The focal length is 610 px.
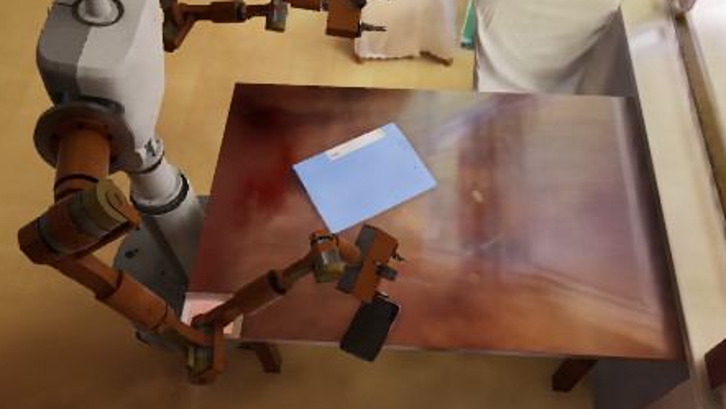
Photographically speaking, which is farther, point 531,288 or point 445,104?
point 445,104

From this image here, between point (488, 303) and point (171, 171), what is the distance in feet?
2.931

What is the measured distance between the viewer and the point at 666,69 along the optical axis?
1807 millimetres

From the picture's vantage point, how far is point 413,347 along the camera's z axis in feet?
4.617

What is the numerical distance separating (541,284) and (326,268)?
23.89 inches

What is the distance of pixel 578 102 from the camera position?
1792mm

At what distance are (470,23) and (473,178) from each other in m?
1.452

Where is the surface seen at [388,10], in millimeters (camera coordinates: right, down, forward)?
(111, -842, 2715)

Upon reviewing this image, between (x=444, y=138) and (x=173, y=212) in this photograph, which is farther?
(x=444, y=138)

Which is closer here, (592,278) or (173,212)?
(592,278)

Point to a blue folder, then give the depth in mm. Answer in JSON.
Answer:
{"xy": [344, 179], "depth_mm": 1642}

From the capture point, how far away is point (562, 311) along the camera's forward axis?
4.724 ft

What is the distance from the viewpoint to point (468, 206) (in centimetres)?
160.6

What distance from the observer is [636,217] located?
5.174 feet

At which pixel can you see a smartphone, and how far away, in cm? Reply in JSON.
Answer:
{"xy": [372, 319], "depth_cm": 142.7}

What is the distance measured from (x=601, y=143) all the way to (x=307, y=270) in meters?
0.969

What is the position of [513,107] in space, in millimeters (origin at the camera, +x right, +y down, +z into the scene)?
(434, -279, 1787)

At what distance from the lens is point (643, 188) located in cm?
162.6

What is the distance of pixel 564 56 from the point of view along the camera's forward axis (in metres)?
2.096
